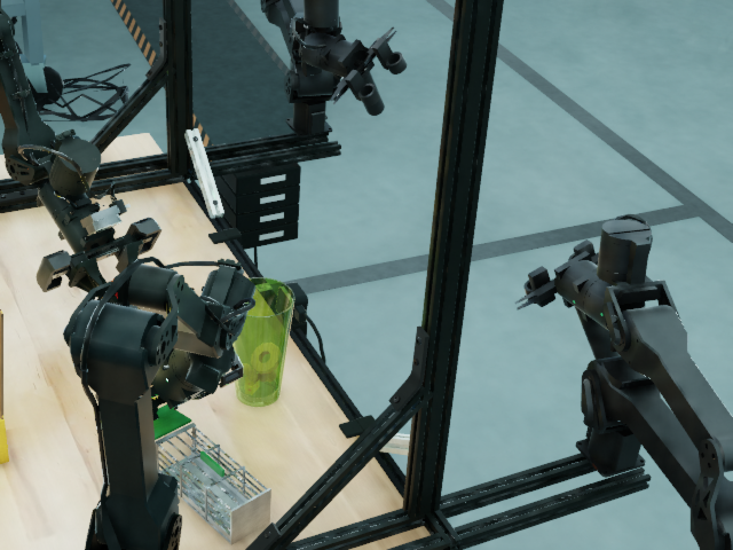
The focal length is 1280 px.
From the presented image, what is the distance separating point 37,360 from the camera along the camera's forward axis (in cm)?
173.2

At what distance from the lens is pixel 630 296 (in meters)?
1.472

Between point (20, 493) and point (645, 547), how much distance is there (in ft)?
5.081

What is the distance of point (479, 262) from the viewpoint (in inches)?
138.57

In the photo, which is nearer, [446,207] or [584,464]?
[446,207]

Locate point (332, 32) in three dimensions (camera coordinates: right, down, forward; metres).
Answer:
(-0.057, -0.406, 2.143)

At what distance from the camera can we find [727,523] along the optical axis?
4.302 ft

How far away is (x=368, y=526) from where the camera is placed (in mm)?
1497

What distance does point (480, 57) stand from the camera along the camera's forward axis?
1.181 meters

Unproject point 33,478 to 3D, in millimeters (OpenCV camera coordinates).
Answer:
(-402, 246, 1546)

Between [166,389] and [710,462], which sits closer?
[710,462]

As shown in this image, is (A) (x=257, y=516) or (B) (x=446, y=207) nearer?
(B) (x=446, y=207)

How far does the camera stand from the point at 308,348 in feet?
5.893

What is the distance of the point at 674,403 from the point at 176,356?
21.66 inches

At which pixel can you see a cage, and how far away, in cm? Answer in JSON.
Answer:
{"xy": [202, 485], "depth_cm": 148.2}

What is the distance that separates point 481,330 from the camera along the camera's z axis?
326.1 cm

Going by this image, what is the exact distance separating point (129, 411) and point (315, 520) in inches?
16.85

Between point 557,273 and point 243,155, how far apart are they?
82.0 cm
